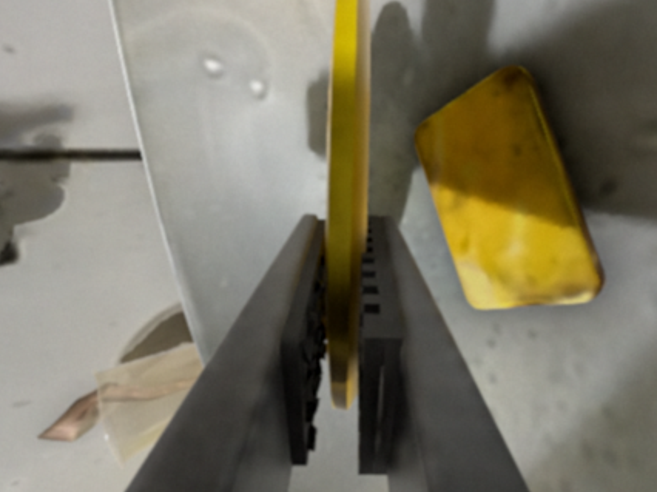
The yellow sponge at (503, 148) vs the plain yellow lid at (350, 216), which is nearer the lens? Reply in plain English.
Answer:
Of the yellow sponge at (503, 148) and the plain yellow lid at (350, 216), the one in front from the camera's view is the plain yellow lid.
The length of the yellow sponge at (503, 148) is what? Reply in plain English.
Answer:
Measured along its longest side, the yellow sponge at (503, 148) is about 100 mm.
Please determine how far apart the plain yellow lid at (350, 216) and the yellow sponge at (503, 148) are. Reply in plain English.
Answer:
As the crow flies, the plain yellow lid at (350, 216) to the yellow sponge at (503, 148) is 115 mm.
